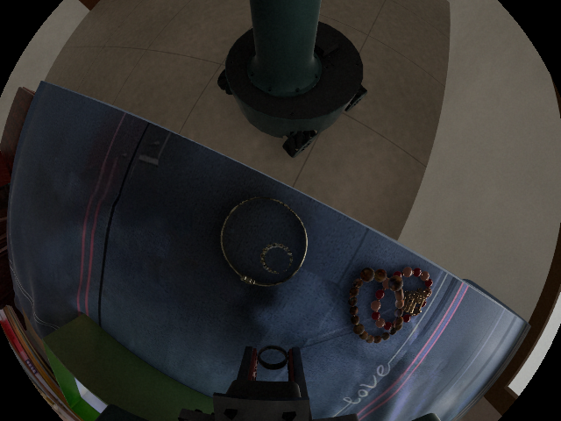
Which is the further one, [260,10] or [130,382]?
[260,10]

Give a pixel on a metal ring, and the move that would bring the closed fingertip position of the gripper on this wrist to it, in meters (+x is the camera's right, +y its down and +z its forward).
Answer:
(281, 364), offset (0.006, 0.007, -0.002)

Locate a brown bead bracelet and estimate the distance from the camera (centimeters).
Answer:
(394,285), 12.6 centimeters

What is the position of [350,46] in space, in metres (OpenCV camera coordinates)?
(0.259, -0.610, 0.574)

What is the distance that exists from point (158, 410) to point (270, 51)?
0.666 m

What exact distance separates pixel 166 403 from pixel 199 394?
42 millimetres

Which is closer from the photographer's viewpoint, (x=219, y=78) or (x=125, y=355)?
(x=125, y=355)

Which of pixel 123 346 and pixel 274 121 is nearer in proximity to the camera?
pixel 123 346

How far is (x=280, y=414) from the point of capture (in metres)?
0.038

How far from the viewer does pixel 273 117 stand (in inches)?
23.42

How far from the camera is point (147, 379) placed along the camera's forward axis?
0.132 meters

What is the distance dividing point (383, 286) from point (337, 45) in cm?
76.8

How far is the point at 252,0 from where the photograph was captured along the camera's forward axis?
263 mm

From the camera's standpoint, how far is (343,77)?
0.584 meters

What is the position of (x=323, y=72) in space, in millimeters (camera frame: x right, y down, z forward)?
(146, -464, 583)

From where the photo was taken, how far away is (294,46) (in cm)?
39.0

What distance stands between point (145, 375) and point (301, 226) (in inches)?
8.78

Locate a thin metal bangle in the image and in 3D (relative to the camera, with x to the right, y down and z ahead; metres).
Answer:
(249, 281), at (-0.021, 0.049, 0.137)

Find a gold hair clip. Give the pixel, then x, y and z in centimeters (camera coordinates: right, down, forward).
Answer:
(411, 310), at (10.2, 7.8, 12.6)

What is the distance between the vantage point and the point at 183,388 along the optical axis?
0.148 m

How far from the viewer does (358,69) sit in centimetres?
58.0
